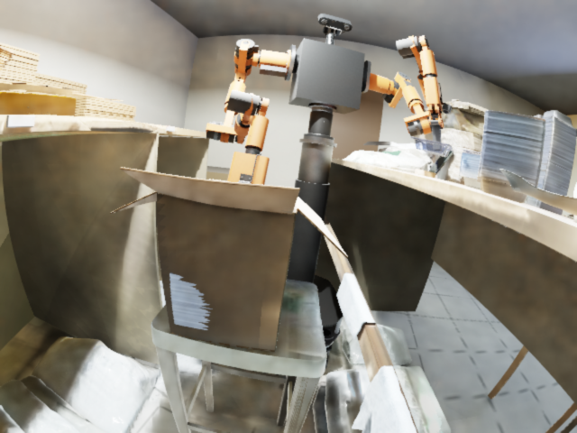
How far away from the viewer does the plastic stool at (304, 324) sit in cm? A rough figure will do. Leave out the unit.
56
From the camera's point of view, which is nearer: the surface at (398, 164) or the cardboard box at (207, 230)?
cardboard box at (207, 230)
Order the surface at (88, 373) and the surface at (177, 266) by distance to the camera: which is closest?
surface at (177, 266)
